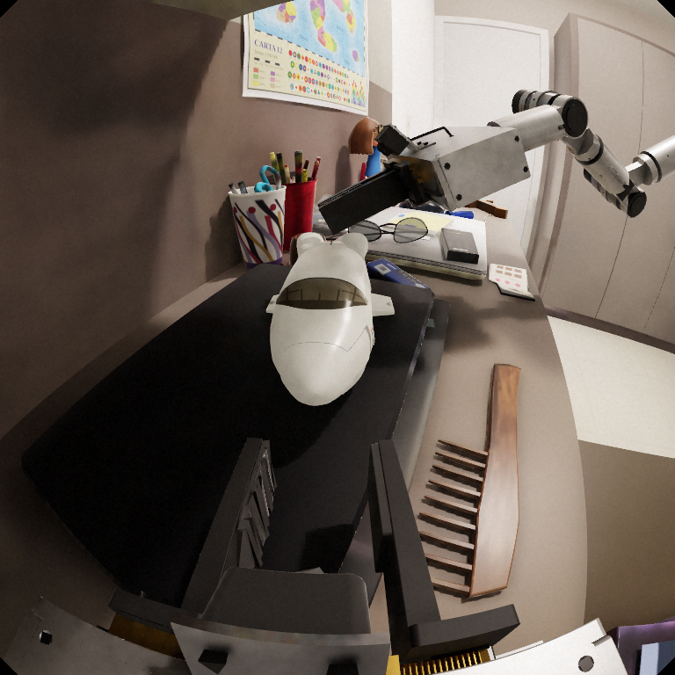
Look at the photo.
Question: How far apart, point to point, are the sunglasses at (x=369, y=229) and pixel (x=364, y=613)? Answer in centimetres.
Answer: I get 51.5 cm.

Question: how much further is the sunglasses at (x=369, y=229) than the wooden comb at (x=504, y=480) from the cam
Answer in centimetres.
Answer: The gap is 32.5 cm.

Question: What's the depth of the black handheld gadget at (x=453, y=250) in this frame? Answer in centimetres.
Answer: Approximately 43.6 cm.

